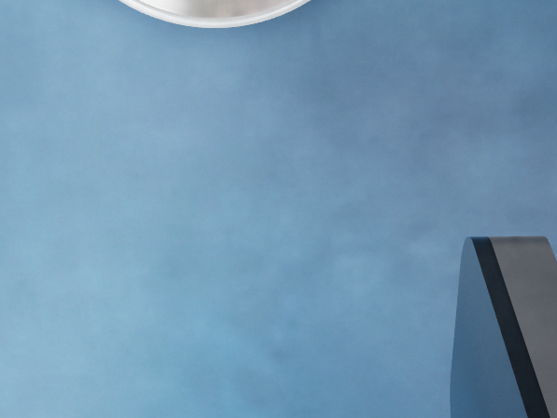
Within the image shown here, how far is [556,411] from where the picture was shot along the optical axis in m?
0.103

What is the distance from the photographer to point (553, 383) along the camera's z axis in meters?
0.106

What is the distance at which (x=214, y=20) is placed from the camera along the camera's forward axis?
19.7 centimetres

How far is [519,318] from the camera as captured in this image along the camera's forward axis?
0.374ft

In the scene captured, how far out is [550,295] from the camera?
117 mm

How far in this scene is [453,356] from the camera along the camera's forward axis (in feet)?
0.443

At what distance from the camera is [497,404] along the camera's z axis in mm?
114

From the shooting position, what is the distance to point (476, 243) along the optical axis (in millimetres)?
124

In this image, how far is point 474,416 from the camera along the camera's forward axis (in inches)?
4.89
